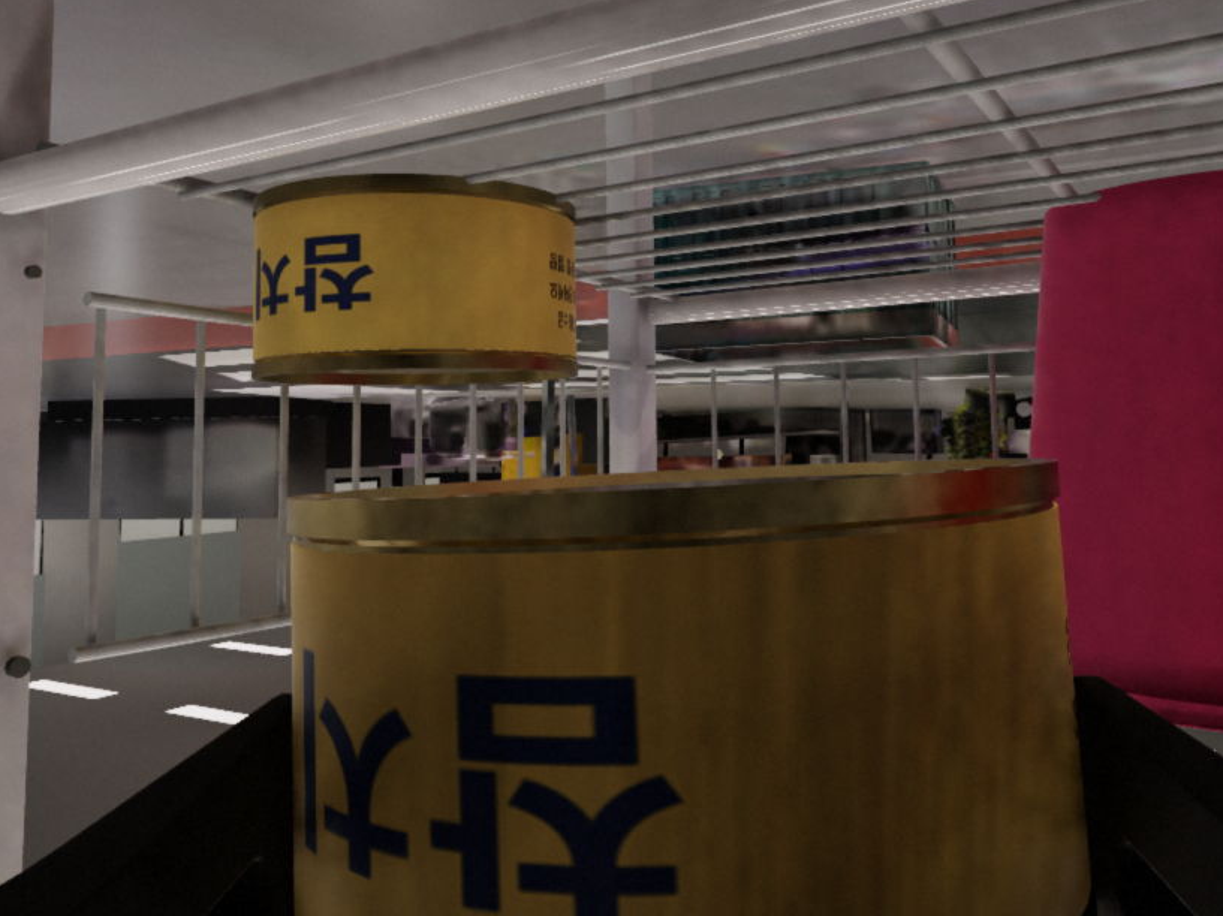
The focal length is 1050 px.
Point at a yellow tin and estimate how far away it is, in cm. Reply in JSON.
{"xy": [809, 880], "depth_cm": 6.9}
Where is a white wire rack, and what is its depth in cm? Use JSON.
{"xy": [583, 48], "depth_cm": 13.1}
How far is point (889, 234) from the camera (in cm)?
147.0
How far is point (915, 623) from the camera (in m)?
0.073
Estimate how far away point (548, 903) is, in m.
0.069
